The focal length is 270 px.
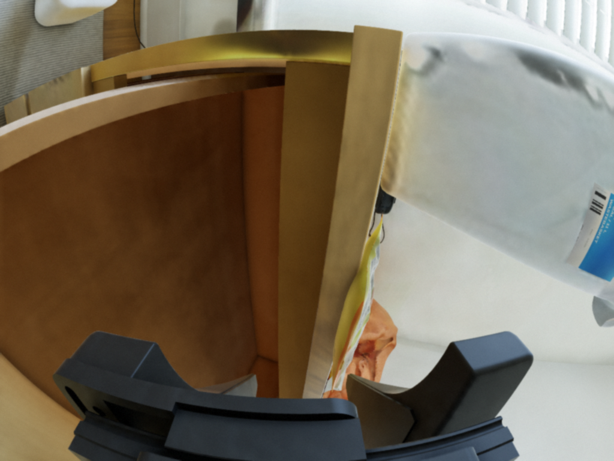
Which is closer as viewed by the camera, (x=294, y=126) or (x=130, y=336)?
(x=294, y=126)

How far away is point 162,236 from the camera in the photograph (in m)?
0.283

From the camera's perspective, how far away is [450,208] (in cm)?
16.0

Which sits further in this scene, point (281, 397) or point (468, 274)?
point (468, 274)

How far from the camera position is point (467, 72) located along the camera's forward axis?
11.9 centimetres

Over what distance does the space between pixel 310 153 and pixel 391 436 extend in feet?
0.611

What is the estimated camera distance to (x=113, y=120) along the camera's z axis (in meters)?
0.094

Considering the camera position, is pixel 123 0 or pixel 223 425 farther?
pixel 123 0

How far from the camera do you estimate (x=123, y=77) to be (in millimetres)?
184

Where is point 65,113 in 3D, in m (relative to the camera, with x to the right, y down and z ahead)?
(-0.094, -0.046, 0.069)

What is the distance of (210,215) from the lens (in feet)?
1.226

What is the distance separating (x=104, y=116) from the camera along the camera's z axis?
0.088m

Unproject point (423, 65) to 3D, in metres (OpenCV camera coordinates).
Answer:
(0.070, -0.099, 0.132)

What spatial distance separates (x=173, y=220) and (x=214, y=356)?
311 mm

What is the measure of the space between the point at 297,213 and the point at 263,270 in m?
0.328

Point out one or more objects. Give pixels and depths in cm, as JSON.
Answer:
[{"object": "snack packet", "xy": [370, 258], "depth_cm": 17.7}]

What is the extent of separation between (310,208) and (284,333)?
0.190 metres

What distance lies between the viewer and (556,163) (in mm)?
108
